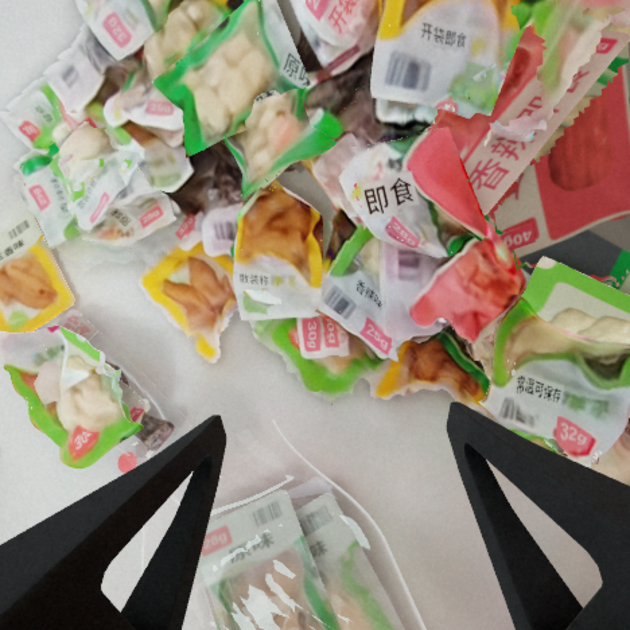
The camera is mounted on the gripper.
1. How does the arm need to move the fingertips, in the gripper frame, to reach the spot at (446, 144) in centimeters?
6.9 cm right, 10.3 cm up and 12.2 cm forward
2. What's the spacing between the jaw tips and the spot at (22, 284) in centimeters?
35.9 cm
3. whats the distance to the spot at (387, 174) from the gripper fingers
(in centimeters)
15.1 cm
